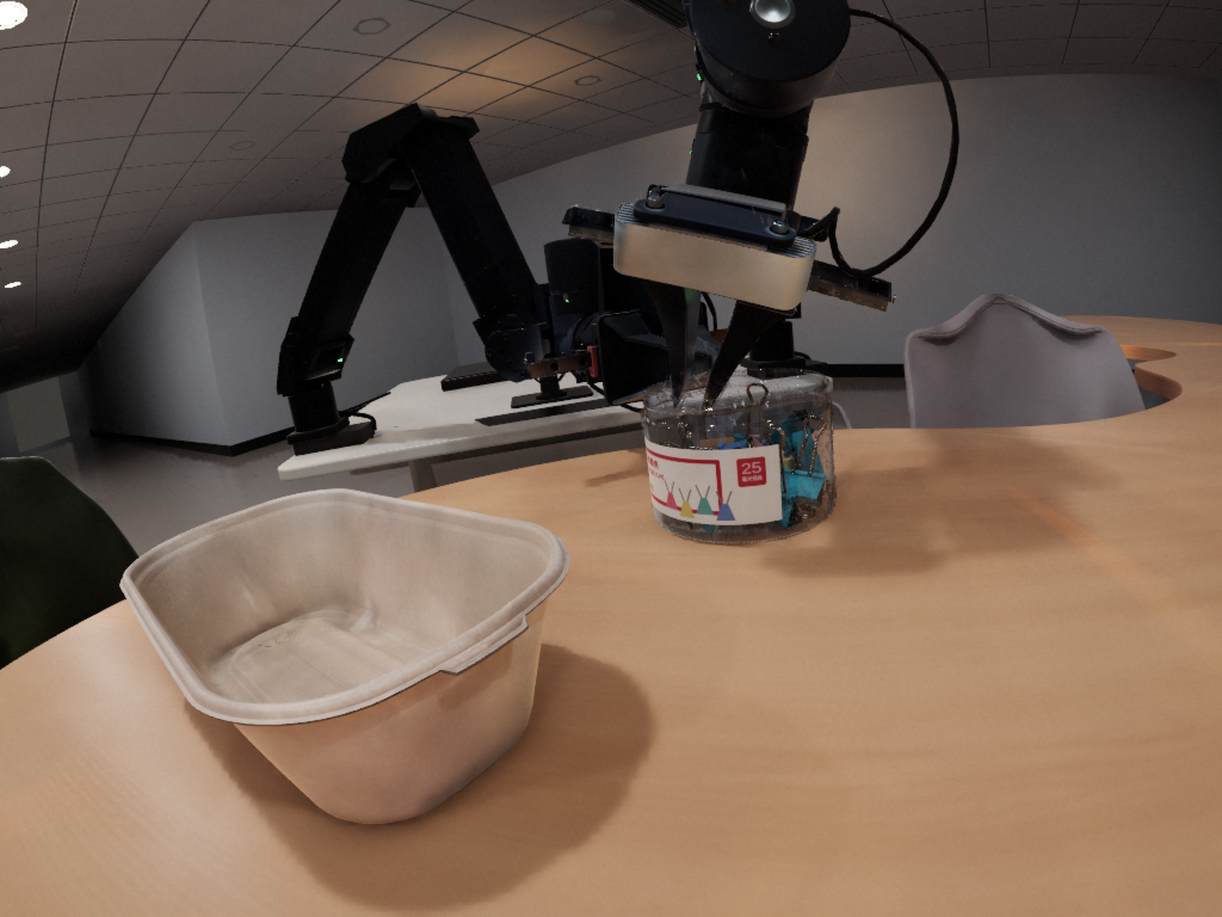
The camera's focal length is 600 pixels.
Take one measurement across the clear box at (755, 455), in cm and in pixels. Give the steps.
True span ≈ 9.3 cm
Edge pixels: (648, 464), (833, 449)
Span in the image = √((833 − 648)² + (464 − 449)²) = 186 px
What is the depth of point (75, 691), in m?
0.184
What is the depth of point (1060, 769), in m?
0.108
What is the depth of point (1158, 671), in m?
0.125
